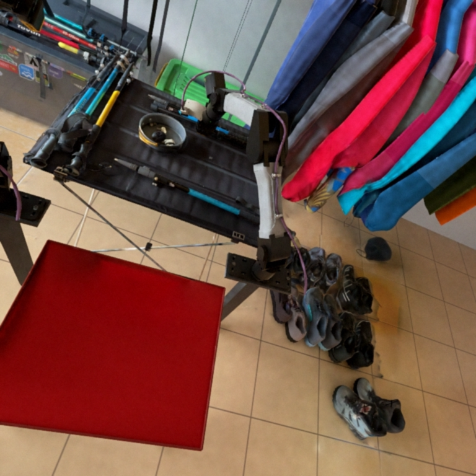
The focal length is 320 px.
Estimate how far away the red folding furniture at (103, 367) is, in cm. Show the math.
Physical span ~ 41.2 cm
Opposite edges: (94, 437), (119, 258)
Span in the image = sqrt((119 - 94)**2 + (437 - 258)**2) = 181 px
Depth = focal length * physical span / span in the image = 320 * 41.2 / 181 = 72.8 cm
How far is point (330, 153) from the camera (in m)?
1.27
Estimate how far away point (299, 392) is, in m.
1.34
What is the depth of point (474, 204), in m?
1.50
